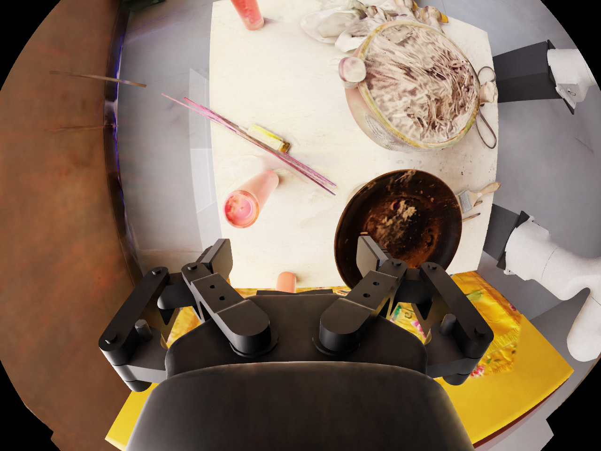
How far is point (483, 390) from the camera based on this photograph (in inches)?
13.01

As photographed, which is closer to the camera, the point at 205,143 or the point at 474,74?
the point at 474,74

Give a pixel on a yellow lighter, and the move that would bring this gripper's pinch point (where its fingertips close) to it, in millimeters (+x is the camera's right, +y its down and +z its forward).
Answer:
[258, 134], offset (-65, -166, 197)

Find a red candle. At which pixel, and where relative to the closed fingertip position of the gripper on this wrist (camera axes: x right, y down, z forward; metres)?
(249,202), offset (-0.045, -0.037, 0.061)

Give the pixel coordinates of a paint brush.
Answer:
(468,202)

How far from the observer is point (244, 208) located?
218 mm

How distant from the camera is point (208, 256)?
116mm

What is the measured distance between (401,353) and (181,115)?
1.031 meters

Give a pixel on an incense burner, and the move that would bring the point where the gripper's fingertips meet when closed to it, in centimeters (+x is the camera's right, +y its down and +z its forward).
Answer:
[400,99], offset (11.2, -15.1, 4.9)

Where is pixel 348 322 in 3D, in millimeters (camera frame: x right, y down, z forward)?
(13, 27, 58)

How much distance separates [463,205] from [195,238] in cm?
100.2

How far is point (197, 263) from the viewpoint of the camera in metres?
0.106

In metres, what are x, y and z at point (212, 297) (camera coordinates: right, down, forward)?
(-0.031, 0.025, 0.073)

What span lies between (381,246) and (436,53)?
0.816 feet

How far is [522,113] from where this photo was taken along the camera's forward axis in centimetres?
73.5

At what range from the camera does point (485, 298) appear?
0.641m

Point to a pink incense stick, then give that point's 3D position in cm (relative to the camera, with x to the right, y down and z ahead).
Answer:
[218, 119], at (-14.1, -18.2, 34.3)

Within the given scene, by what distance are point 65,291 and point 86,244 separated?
227 mm

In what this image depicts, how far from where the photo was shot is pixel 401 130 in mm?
224

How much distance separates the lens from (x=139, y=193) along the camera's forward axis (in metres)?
0.886

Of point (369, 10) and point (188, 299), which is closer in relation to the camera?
point (188, 299)

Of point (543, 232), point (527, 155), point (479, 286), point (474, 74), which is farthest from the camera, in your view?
point (527, 155)
